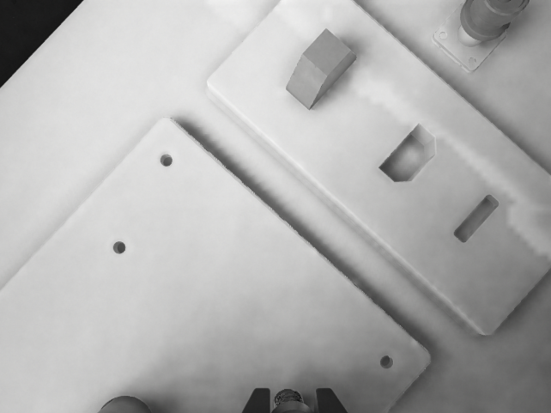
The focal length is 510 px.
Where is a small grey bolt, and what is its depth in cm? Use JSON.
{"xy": [289, 409], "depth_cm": 12.5}
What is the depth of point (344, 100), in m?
0.157
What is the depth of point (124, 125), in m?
0.165
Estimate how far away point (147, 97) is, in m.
0.165
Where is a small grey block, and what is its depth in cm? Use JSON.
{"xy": [327, 69], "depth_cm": 14.0}
